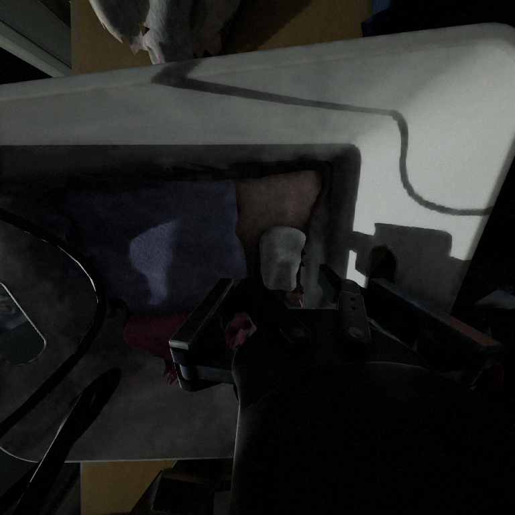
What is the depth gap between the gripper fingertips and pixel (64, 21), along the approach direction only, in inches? It's 4 inches.
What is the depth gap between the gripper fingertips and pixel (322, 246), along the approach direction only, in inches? It's 3 inches.
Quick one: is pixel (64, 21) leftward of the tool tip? Yes
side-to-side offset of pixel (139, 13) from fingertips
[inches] It's 5 inches left.
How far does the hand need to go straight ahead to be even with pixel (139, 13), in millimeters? I'd say 42 millimeters.
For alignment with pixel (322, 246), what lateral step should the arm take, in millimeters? 63 millimeters right or so.
